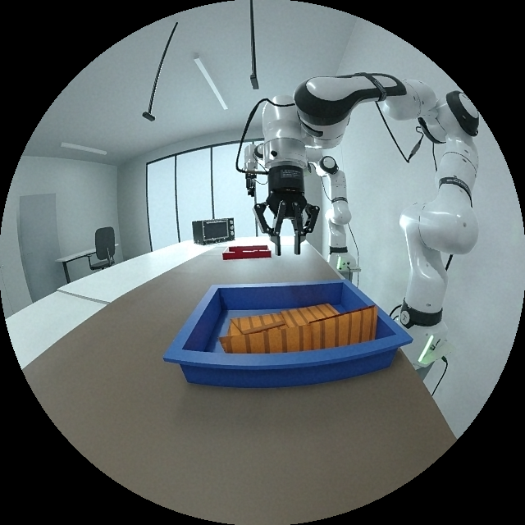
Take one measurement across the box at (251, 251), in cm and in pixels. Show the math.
Physical span ≈ 28.0 cm
Edges: (222, 253), (271, 250)
Span in the image = √((271 - 222)² + (253 - 250)²) = 49 px
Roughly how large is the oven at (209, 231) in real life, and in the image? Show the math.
Physical span ≈ 42.5 cm
Edges: (192, 233), (234, 230)
Span in the image = √((234 - 192)² + (233 - 230)²) = 42 px
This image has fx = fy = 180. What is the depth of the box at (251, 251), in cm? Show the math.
Distance from the camera = focal length · physical span / span in the image = 180 · 28.0 / 49 = 102.9 cm
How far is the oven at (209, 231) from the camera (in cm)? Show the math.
Distance from the camera = focal length · physical span / span in the image = 180 · 42.5 / 42 = 182.1 cm
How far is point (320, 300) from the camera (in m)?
0.454
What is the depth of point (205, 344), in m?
0.318
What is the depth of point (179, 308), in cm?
48.0
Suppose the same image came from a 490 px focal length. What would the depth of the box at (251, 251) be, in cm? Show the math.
Distance from the camera = focal length · physical span / span in the image = 490 · 28.0 / 49 = 280.0 cm
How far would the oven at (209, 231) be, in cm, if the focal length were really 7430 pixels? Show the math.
Distance from the camera = focal length · physical span / span in the image = 7430 · 42.5 / 42 = 7518.5 cm
